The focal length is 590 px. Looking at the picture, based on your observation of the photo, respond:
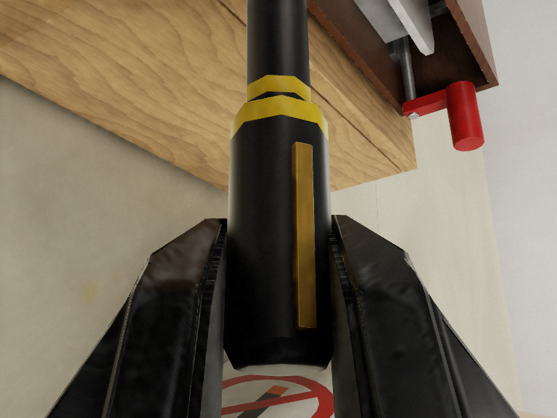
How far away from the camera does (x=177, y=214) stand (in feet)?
0.746

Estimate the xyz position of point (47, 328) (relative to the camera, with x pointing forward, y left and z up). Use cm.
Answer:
(16.6, 6.5, -3.4)

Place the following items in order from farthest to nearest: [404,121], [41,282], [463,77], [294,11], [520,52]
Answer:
[520,52] > [404,121] > [463,77] > [41,282] > [294,11]

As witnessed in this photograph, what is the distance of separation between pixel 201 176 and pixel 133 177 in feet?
0.118

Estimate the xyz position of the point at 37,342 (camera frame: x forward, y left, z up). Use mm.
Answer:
(163, 67, -37)

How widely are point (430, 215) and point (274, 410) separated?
1.234 ft

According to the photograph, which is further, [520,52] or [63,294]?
[520,52]

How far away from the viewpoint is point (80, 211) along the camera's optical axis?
0.613ft

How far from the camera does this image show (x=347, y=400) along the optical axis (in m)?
0.061

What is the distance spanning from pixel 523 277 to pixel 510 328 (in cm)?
6.7

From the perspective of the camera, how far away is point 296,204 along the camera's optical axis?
78 millimetres

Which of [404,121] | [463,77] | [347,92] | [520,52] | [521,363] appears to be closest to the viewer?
[347,92]

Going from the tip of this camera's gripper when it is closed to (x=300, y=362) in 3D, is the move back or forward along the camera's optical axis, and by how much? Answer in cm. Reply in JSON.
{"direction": "back", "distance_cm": 1.9}

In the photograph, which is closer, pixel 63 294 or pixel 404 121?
pixel 63 294

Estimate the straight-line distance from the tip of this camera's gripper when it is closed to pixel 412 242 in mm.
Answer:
393

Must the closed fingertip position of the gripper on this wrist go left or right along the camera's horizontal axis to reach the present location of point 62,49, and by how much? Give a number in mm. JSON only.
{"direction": "left", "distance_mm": 59}

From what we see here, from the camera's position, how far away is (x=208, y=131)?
20.6 cm

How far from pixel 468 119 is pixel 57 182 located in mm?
134

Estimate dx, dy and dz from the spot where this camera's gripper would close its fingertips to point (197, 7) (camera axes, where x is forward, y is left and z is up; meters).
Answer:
(0.056, 0.020, 0.054)

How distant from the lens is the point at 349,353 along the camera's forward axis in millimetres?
58

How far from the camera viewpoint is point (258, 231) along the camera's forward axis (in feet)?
0.257

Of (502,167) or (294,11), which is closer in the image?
(294,11)

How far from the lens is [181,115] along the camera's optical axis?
0.641ft

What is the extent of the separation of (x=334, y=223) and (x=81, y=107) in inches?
5.11

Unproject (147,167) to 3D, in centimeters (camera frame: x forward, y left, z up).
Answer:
(21.9, 4.9, 1.5)

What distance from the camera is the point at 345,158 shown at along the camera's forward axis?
0.230 m

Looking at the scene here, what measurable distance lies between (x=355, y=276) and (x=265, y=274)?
0.016 metres
